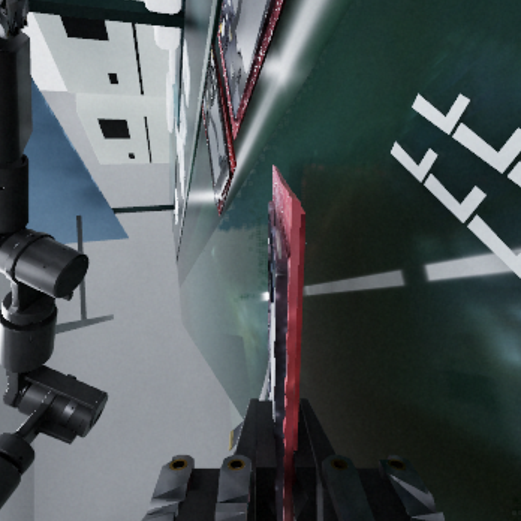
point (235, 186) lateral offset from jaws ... left 2.1 inches
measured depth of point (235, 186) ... 20.3 inches
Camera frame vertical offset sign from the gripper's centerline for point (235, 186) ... up
